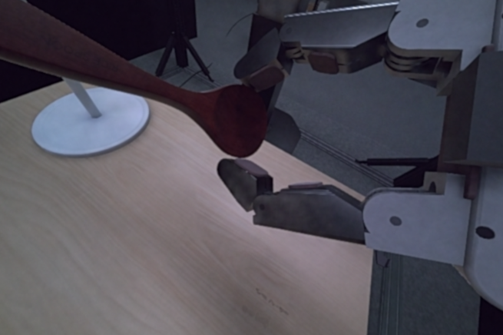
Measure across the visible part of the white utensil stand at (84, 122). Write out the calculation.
True span ≈ 20.9 cm
Endpoints: (40, 111), (138, 136)
Span in the image = √((138 - 40)² + (136 - 111)²) = 101 px
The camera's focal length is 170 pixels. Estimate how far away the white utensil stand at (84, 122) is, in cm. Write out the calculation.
Depth = focal length · true span / span in the image = 170 · 20.9 / 101 = 35.2 cm
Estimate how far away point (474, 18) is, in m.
0.08
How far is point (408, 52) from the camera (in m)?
0.10
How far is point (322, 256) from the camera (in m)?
0.29
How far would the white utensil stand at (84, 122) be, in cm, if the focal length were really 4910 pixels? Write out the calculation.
Depth = focal length · true span / span in the image = 4910 · 20.9 / 101 = 1016.0 cm
